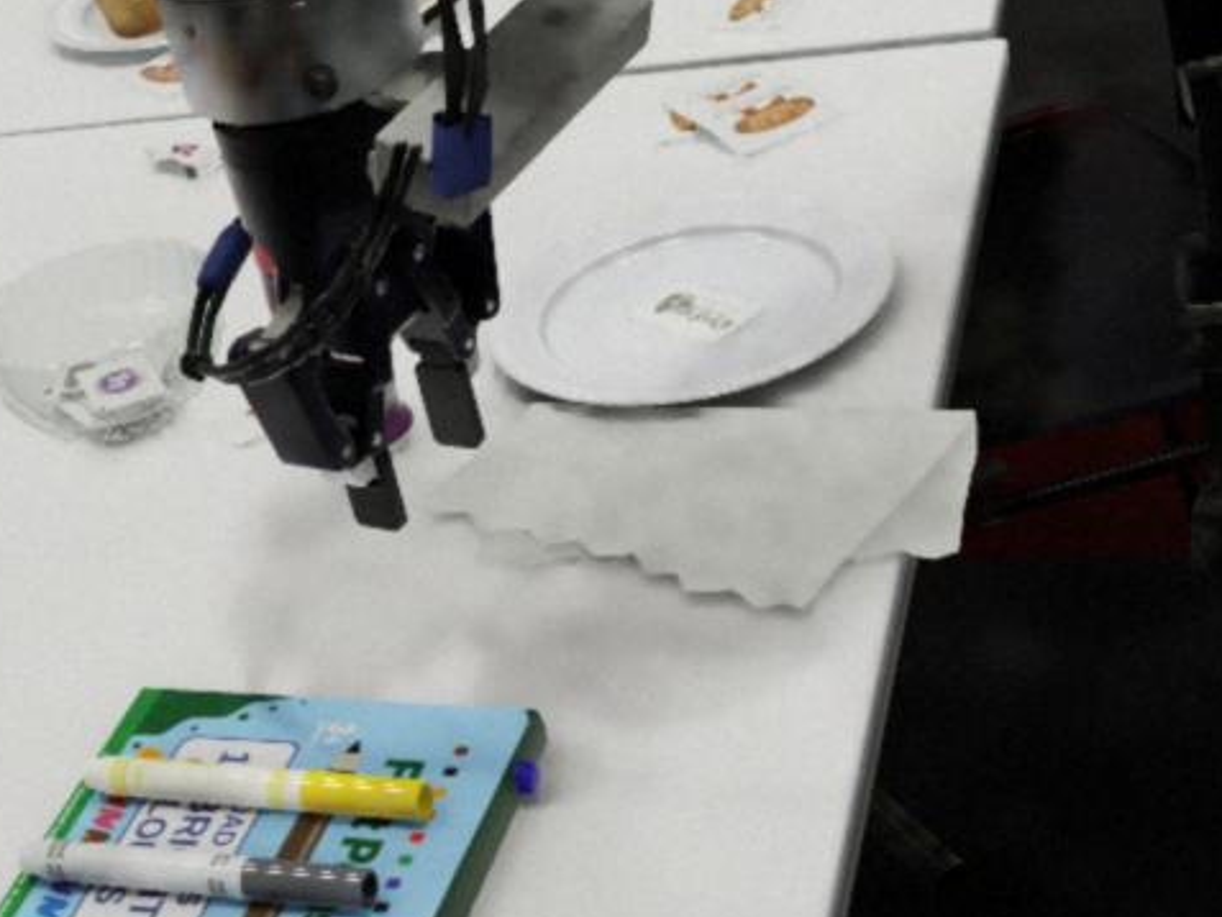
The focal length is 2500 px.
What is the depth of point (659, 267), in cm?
119.8
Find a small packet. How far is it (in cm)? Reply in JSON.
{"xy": [803, 108], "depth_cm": 129.6}
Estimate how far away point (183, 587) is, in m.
1.07
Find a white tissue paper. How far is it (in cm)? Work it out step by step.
Position in the image: (821, 480)
Endpoints: (423, 501), (963, 509)
Size in the image = √((963 - 423)² + (509 - 501)²) = 540 px
Physical size ≈ 22.9 cm
Distance = focal length × physical size / size in the image = 2500 × 22.9 / 540 = 106.0 cm
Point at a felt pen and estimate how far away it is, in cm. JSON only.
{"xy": [85, 867], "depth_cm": 87.7}
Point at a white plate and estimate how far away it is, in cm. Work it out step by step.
Position in the image: (562, 347)
Endpoints: (487, 339), (894, 258)
Size in the image = √((894 - 487)² + (339 - 258)²) = 415 px
Physical size ≈ 18.9 cm
Distance = focal length × physical size / size in the image = 2500 × 18.9 / 415 = 113.9 cm
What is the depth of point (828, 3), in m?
1.41
